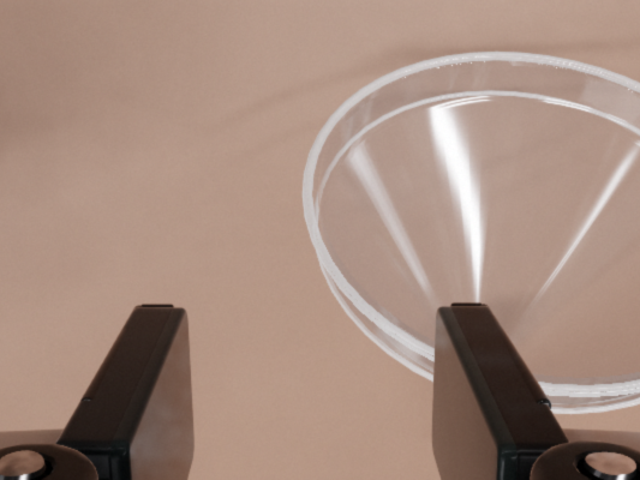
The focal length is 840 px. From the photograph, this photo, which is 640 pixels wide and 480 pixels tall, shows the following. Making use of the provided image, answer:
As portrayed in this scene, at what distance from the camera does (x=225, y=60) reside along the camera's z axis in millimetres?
209

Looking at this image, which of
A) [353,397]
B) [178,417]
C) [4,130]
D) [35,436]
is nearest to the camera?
[35,436]

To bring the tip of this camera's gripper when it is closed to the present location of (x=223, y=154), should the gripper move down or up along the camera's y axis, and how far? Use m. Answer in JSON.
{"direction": "up", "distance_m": 0.042}

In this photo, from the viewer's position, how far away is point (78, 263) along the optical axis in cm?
23.0

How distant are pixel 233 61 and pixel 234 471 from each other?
0.132m

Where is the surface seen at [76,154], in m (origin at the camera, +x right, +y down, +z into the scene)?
(-0.063, -0.022, 0.216)

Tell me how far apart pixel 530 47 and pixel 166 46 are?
9.1cm

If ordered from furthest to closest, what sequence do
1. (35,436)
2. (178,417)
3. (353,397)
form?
(353,397), (178,417), (35,436)

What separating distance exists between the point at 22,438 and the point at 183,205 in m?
0.147

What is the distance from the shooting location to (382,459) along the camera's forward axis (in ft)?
0.890

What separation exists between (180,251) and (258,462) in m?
0.079

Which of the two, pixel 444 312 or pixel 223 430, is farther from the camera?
pixel 223 430

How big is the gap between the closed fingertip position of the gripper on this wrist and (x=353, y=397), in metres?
0.149

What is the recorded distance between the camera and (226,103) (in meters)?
0.214

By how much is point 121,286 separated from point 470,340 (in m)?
0.154

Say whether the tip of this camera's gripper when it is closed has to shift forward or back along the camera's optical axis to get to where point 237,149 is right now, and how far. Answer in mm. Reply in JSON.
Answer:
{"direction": "forward", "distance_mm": 105}

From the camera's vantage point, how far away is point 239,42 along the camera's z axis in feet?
0.679

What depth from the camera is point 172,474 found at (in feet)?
0.318

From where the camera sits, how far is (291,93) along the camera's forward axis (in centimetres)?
21.4

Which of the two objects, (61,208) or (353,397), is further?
(353,397)

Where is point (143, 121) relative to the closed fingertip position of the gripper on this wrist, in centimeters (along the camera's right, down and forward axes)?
(-4.4, -5.0, 10.0)

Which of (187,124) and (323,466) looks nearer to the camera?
(187,124)

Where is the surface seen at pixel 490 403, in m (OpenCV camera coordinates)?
(0.017, 0.016, 0.083)

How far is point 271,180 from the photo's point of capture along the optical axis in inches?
8.83

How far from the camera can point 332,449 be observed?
26.8 centimetres

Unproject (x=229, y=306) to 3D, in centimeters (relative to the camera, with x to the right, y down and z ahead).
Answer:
(-2.6, 1.9, 24.0)
